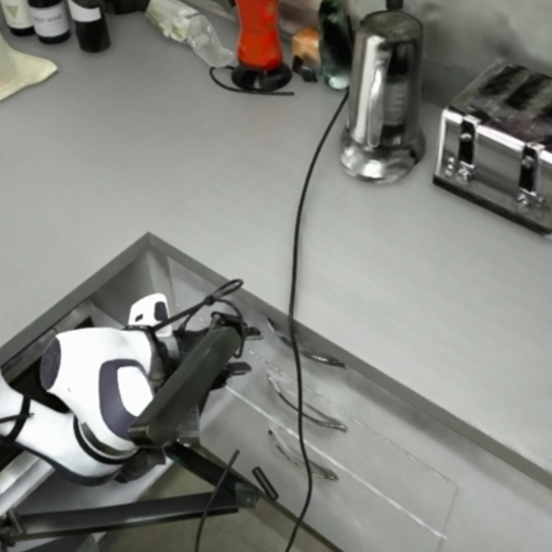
- How far from the camera would you say the steel toaster seen at (531, 157) is (metres)? Answer in JSON.
- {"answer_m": 1.23}
- I need to know which of pixel (97, 44) and the steel kettle seen at (377, 67) is farther from the camera. Answer in JSON.
- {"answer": "pixel (97, 44)"}
- Tell me the distance between the camera and the drawer seen at (394, 545). Use metres. Answer in JSON.
- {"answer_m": 1.57}
- How far is the steel kettle seen at (377, 67) to the cream printed cloth seen at (29, 66) (metres)? Answer in JSON.
- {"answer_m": 0.86}
